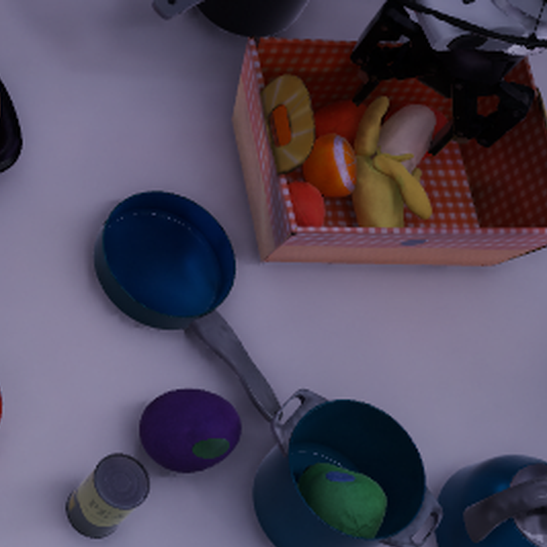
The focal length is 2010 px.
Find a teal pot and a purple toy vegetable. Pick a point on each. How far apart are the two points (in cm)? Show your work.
Teal pot: pixel (359, 449), depth ≈ 157.0 cm
Purple toy vegetable: pixel (203, 429), depth ≈ 149.3 cm
Difference in the image plane ≈ 12.8 cm
Depth difference = 157.0 - 149.3 = 7.7 cm
Straight-line distance = √(difference in the image plane² + depth difference²) = √(12.8² + 7.7²) = 14.9 cm
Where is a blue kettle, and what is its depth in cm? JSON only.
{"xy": [474, 535], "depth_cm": 154.7}
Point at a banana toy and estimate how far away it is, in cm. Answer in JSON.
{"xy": [380, 197], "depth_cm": 165.0}
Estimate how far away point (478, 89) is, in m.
1.578
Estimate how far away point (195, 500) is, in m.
1.534
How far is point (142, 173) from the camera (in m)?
1.643
